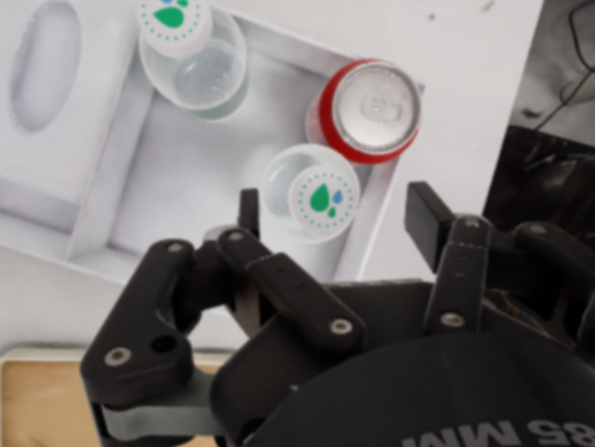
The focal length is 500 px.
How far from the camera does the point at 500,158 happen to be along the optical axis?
2.693ft

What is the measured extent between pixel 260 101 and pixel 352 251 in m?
0.14

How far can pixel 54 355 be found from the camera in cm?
39.7

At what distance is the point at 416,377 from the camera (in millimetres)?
72

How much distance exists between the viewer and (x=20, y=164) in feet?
1.07

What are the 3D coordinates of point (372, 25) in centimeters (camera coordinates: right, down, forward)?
(6.1, -16.2, 41.0)

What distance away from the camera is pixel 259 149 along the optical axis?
1.345 feet

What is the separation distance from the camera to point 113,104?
329 millimetres

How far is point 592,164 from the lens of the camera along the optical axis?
2.367ft

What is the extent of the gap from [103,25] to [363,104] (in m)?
0.18

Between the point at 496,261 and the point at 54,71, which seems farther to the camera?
the point at 54,71

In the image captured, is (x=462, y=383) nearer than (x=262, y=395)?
Yes

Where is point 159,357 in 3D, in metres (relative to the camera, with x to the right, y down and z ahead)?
(-0.030, 0.029, 0.108)

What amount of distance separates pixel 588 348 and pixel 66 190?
0.31 m

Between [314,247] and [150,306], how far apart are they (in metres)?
0.30

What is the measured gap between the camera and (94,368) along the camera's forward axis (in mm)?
105

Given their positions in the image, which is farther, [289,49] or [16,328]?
[16,328]

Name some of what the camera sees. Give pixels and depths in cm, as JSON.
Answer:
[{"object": "water bottle", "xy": [219, 83], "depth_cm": 27.2}, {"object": "red drink can", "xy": [369, 132], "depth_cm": 30.3}]
